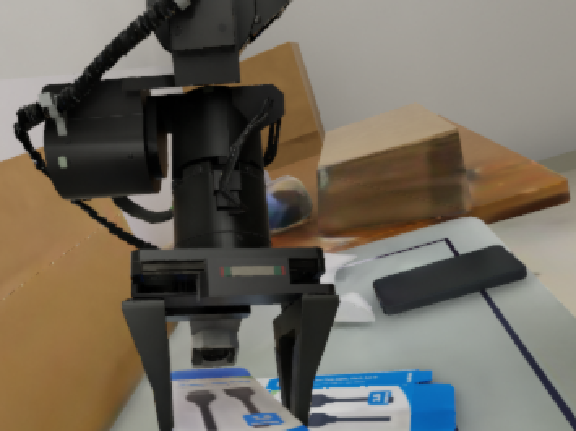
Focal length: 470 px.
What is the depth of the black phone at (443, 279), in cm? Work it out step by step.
Real size ≈ 16.8 cm
Opposite edges: (376, 298), (518, 259)
Size in pixels = √((518 − 376)² + (298 − 259)²) = 147 px
Distance = focal length × real size ÷ size in pixels = 470 × 16.8 ÷ 147 = 53.7 cm
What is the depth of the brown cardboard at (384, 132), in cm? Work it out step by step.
Real size ≈ 21.6 cm
Opposite edges: (321, 151), (439, 116)
Size in pixels = √((439 − 321)² + (151 − 116)²) = 123 px
Distance = focal length × real size ÷ size in pixels = 470 × 21.6 ÷ 123 = 82.5 cm
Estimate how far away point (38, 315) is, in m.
0.506
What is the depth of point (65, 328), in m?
0.537
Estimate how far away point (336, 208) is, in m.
0.823
